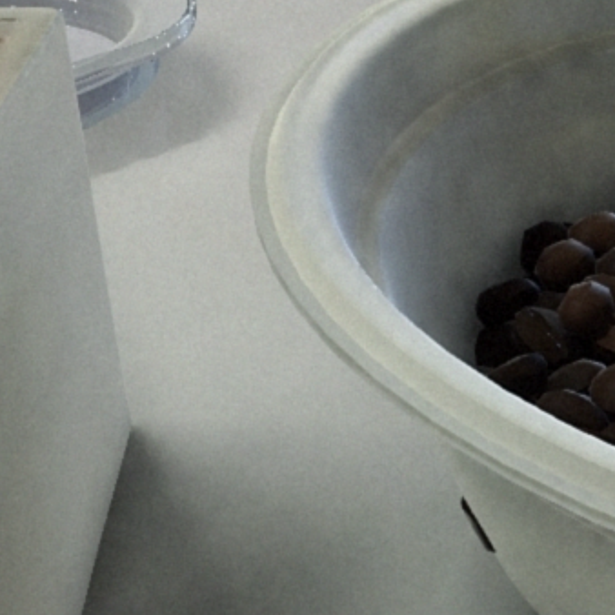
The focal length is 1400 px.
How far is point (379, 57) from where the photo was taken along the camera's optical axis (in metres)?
0.175

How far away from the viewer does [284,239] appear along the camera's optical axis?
134 mm

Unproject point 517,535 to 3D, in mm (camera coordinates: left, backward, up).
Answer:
(-21, -135, -22)

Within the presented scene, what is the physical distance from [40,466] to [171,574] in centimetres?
2.9

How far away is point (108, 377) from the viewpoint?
0.626 ft

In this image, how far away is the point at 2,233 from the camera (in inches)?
5.80

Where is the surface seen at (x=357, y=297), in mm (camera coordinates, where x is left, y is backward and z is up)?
(-4, -122, 1)

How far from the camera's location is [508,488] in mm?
128

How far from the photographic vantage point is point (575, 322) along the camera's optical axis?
174 mm

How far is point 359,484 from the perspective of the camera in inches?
7.56

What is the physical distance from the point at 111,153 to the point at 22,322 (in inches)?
5.10

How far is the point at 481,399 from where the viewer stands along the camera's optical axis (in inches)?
4.24

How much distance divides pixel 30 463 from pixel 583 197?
0.302 ft

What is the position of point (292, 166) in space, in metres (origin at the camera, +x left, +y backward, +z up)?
(0.001, -0.145, 0.014)

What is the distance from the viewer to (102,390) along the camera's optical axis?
18.8 cm

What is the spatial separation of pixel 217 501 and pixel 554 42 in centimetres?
8.0
